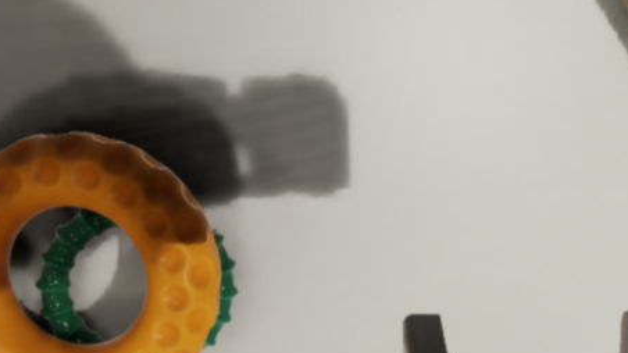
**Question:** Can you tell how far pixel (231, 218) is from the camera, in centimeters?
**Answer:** About 29.0 cm from the camera.

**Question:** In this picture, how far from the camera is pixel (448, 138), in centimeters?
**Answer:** Depth: 29.3 cm.

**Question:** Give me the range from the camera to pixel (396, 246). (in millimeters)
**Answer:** It's roughly 300 mm from the lens.

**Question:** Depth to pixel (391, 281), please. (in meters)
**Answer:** Its depth is about 0.303 m.

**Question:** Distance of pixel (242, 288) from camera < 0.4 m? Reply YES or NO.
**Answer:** YES

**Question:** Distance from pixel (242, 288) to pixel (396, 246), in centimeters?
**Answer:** I'd say 5.5 cm.

